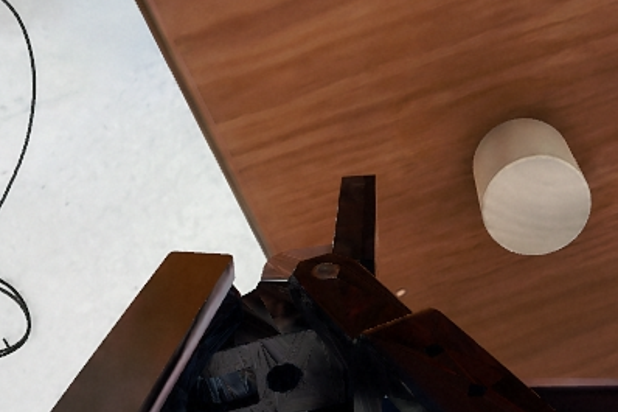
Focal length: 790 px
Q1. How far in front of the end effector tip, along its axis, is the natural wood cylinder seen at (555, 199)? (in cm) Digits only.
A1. 3

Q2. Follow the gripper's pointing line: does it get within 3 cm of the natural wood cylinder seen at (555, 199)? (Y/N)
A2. Y

